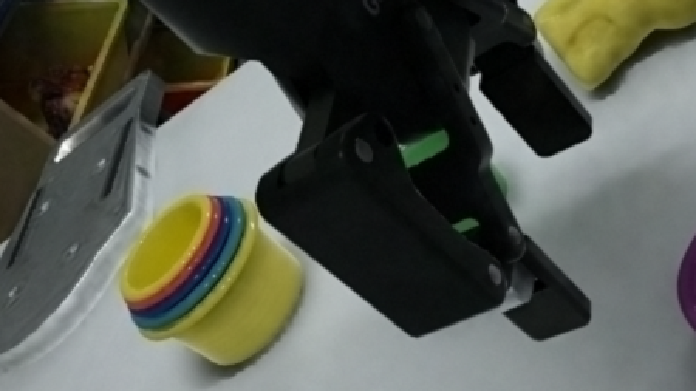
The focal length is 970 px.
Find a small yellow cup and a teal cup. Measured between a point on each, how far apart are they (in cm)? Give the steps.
Small yellow cup: pixel (149, 266), depth ≈ 51.4 cm
Teal cup: pixel (238, 218), depth ≈ 48.6 cm
Gap across the image ≈ 5.9 cm
Depth gap = 51.4 − 48.6 = 2.8 cm
Straight-line distance = √(gap across the image² + depth gap²) = √(5.9² + 2.8²) = 6.5 cm
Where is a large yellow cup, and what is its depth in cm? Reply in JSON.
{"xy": [254, 286], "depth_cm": 48.6}
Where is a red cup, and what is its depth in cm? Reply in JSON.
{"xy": [169, 288], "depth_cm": 46.9}
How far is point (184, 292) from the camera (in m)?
0.468
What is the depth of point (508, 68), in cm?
31.1
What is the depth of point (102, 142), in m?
0.795
